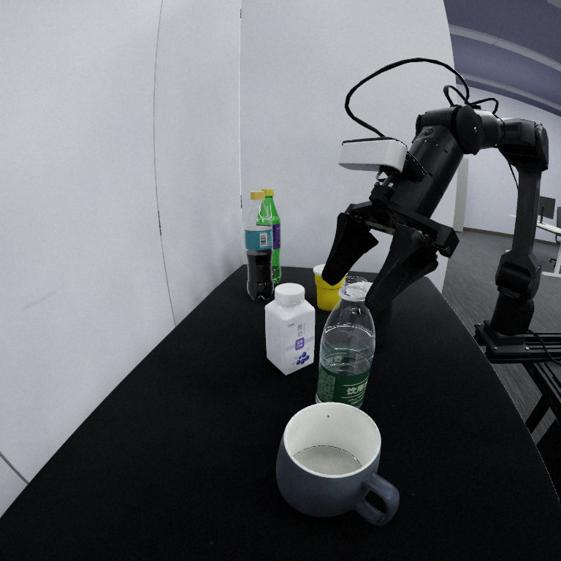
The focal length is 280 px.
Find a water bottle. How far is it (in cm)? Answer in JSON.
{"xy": [348, 342], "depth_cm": 26.1}
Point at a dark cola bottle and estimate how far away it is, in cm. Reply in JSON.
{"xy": [258, 215], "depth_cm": 56.2}
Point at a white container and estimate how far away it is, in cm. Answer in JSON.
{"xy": [299, 326], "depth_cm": 37.3}
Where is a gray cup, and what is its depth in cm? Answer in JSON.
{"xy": [330, 436], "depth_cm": 25.3}
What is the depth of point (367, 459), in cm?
22.2
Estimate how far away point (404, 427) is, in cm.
28.3
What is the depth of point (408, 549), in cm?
14.1
